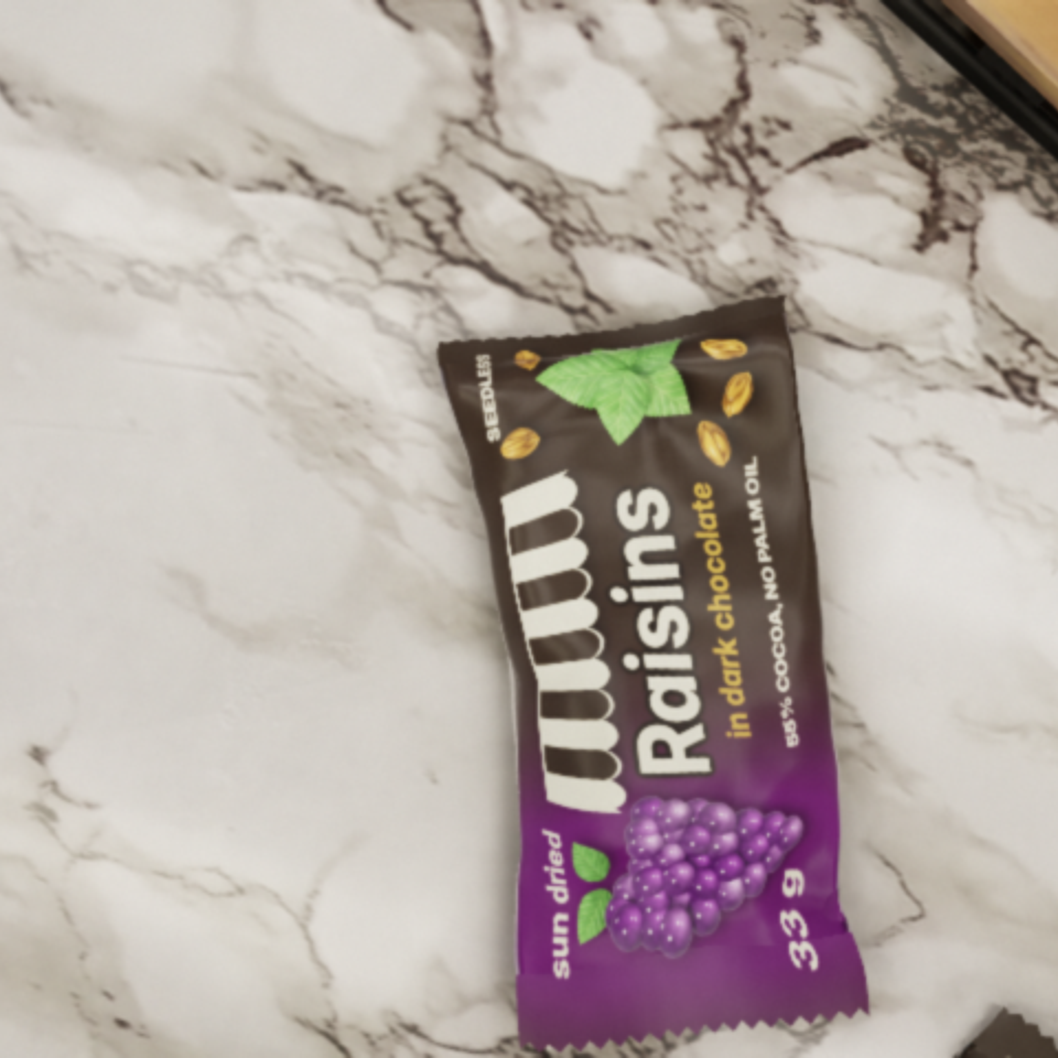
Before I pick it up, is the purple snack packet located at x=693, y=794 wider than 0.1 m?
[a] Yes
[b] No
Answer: [b] No
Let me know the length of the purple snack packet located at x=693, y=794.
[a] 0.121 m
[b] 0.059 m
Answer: [a] 0.121 m
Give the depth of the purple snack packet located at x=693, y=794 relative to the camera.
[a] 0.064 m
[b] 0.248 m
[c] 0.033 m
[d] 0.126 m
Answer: [b] 0.248 m
